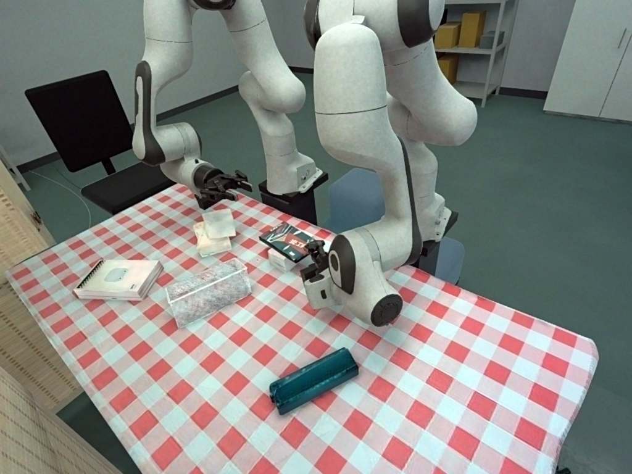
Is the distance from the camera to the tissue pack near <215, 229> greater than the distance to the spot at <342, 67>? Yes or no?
yes
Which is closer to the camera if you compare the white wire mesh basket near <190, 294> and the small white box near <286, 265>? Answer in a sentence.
Measured from the camera, the closer of the white wire mesh basket near <190, 294> and the small white box near <286, 265> is the white wire mesh basket.
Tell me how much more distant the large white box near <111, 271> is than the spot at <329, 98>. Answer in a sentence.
In this image, the large white box near <111, 271> is behind the spot at <329, 98> by roughly 48.2 centimetres.
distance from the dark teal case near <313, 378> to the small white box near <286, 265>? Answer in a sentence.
As the crow flies, the dark teal case near <313, 378> to the small white box near <286, 265> is 34.6 centimetres.
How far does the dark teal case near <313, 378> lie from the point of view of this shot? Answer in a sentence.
The dark teal case near <313, 378> is at a depth of 67.8 centimetres.
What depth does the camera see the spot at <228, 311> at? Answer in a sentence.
The spot at <228, 311> is at a depth of 87.5 centimetres.
